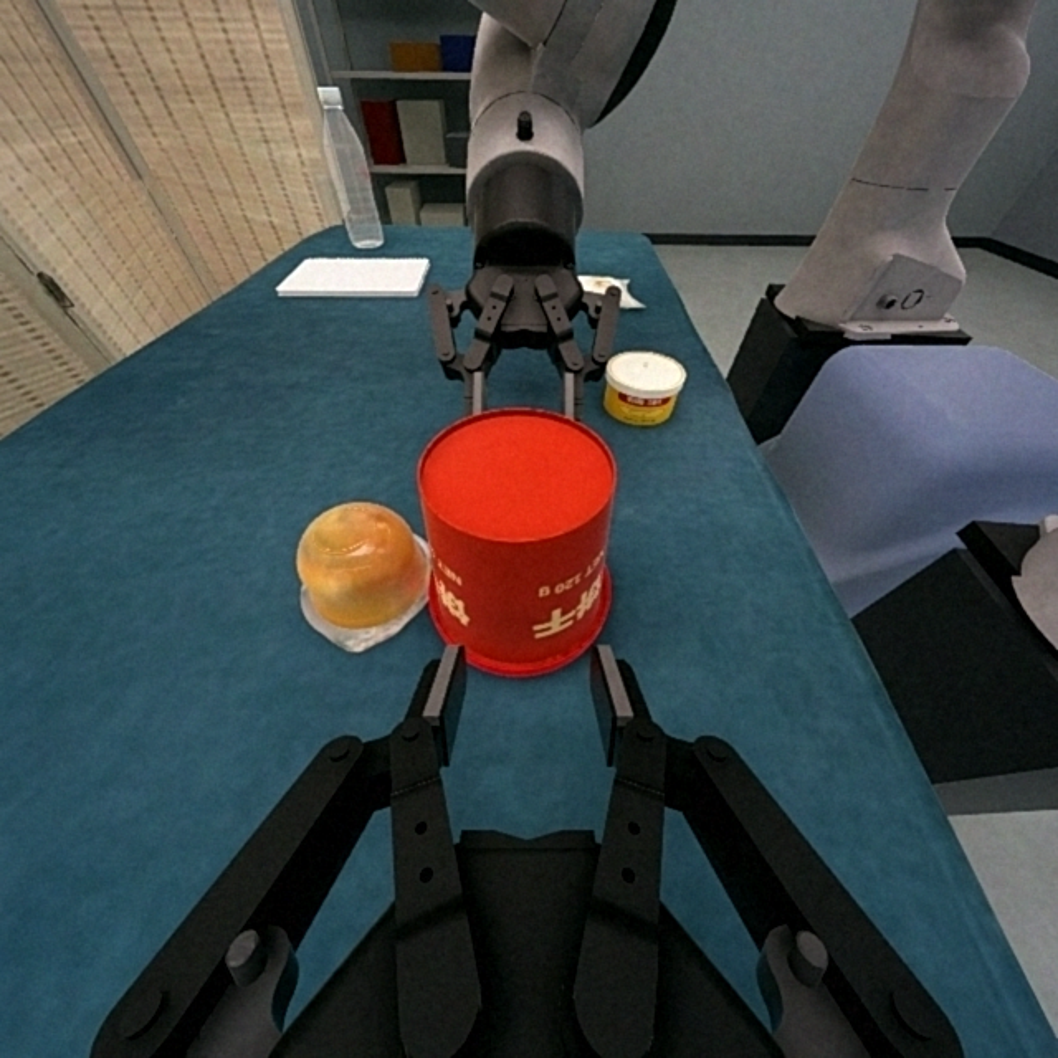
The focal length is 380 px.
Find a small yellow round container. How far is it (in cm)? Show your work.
Pixel: (629, 414)
Edge pixels: (603, 401), (670, 411)
Size in pixels = √((670 − 603)² + (411 − 401)²) = 68 px
Physical size ≈ 6.7 cm
Distance from the camera = focal length × physical size ÷ size in pixels = 380 × 6.7 ÷ 68 = 37.4 cm
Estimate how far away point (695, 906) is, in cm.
16.2
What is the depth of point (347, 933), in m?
0.156
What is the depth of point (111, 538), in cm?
28.5
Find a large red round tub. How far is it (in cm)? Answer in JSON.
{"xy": [511, 518], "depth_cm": 15.8}
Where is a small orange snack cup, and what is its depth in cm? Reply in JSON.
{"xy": [339, 549], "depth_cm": 21.3}
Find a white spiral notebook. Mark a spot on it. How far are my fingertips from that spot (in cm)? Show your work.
Where the fingertips would meet: pixel (528, 671), depth ≈ 15.3 cm
White spiral notebook: pixel (405, 276), depth ≈ 62.2 cm
Ahead = object depth − fingertip depth = 62.2 − 15.3 = 46.9 cm
Right of the fingertips ≈ -20.2 cm
Down from the fingertips ≈ -47.1 cm
Straight-line distance = √(ahead² + right² + down²) = √(46.9² + (-20.2)² + (-47.1)²) = 69.5 cm
